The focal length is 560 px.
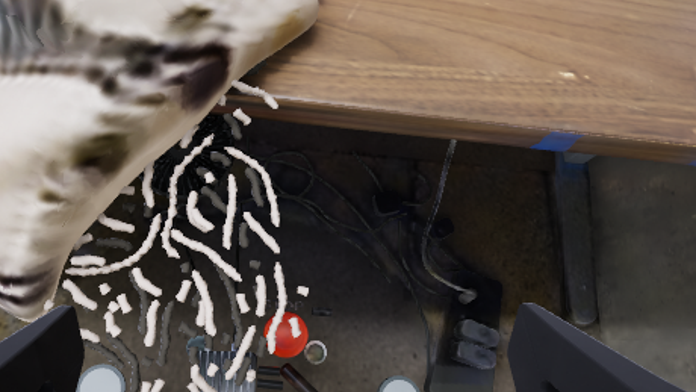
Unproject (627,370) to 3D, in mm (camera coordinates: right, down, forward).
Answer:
(41, 25, 87)

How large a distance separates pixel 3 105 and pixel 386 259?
40.88 inches

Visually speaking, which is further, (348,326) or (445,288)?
(445,288)

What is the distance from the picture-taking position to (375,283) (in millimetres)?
1169

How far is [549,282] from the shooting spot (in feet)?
4.132

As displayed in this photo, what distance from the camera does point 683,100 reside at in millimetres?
336

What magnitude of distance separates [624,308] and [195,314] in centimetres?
85.3

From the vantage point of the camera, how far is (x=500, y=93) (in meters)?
0.310

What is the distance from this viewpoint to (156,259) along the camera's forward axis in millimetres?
1082

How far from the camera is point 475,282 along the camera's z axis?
3.878ft

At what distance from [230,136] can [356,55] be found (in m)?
0.852

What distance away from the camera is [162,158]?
109.6 cm

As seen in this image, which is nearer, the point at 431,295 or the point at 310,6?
the point at 310,6

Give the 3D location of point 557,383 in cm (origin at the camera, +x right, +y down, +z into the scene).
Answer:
(3.5, 3.2, 10.0)

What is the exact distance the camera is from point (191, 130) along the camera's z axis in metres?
0.246

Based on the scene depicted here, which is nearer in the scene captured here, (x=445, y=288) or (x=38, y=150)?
(x=38, y=150)

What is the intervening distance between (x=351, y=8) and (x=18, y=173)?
0.636ft

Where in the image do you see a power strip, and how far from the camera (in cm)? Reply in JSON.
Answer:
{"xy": [448, 376], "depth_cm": 110.5}
